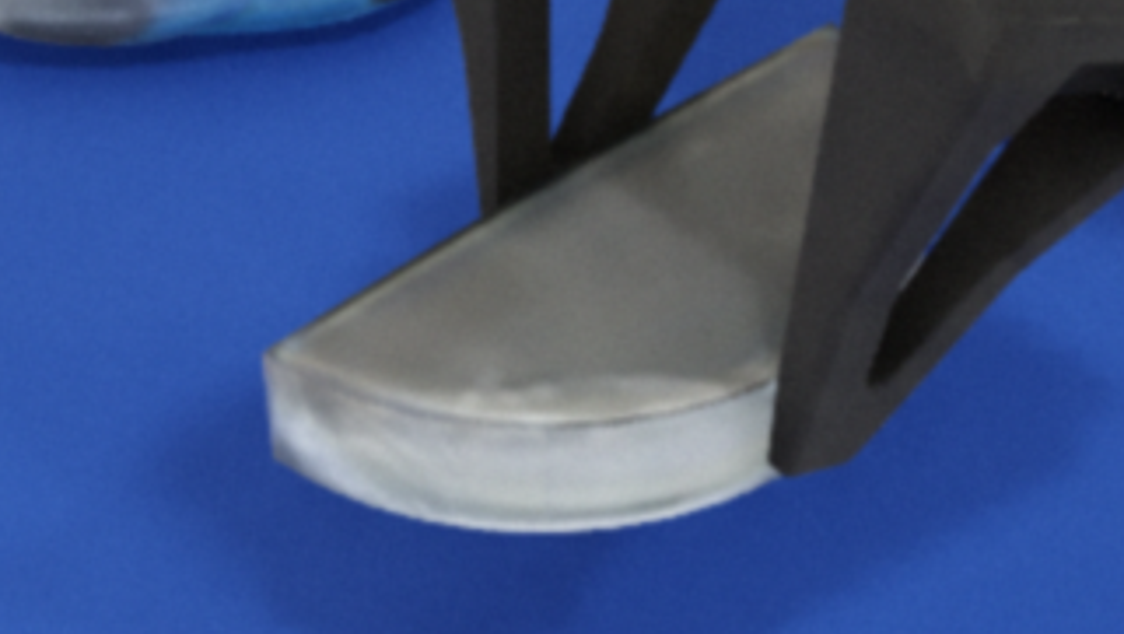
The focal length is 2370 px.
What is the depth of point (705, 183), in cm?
32.2
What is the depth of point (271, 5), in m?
0.456
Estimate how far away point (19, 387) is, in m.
0.389
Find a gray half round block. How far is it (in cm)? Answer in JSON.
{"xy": [386, 397], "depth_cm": 29.3}
